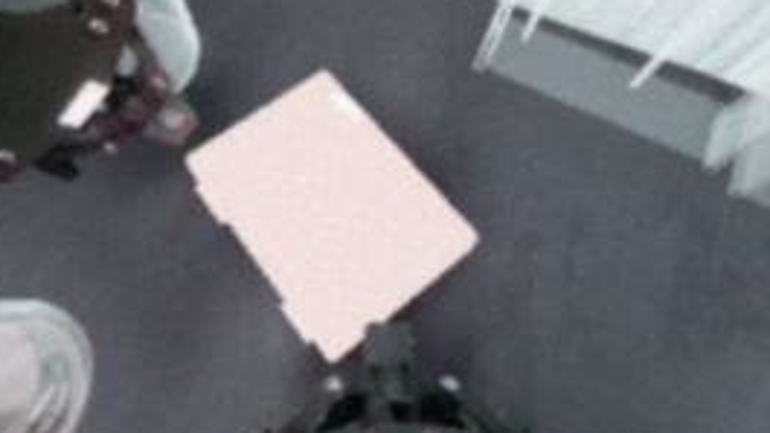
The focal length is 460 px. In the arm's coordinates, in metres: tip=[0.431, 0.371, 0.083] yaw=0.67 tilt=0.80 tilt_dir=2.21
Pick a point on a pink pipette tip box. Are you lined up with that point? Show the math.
Pink pipette tip box: at (353, 231)
Where the gripper would land if lowered straight down: (374, 349)
Error right in the image ≈ -0.012 m
Error up in the image ≈ 0.046 m
Image right, in the arm's axes = (cos(yaw), sin(yaw)) = (cos(0.67), sin(0.67)) = (0.784, 0.621)
Image up, in the arm's axes = (-sin(yaw), cos(yaw)) = (-0.621, 0.784)
Move = error right · image right + error up · image up = -0.012 · (0.784, 0.621) + 0.046 · (-0.621, 0.784) = (-0.038, 0.029) m
Goal = tip + move = (0.431, 0.371) + (-0.038, 0.029) = (0.393, 0.400) m
Length of the move = √((-0.038)² + 0.029²) = 0.048 m
Lined up (within 0.02 m)? 0.048 ≥ 0.02, so no
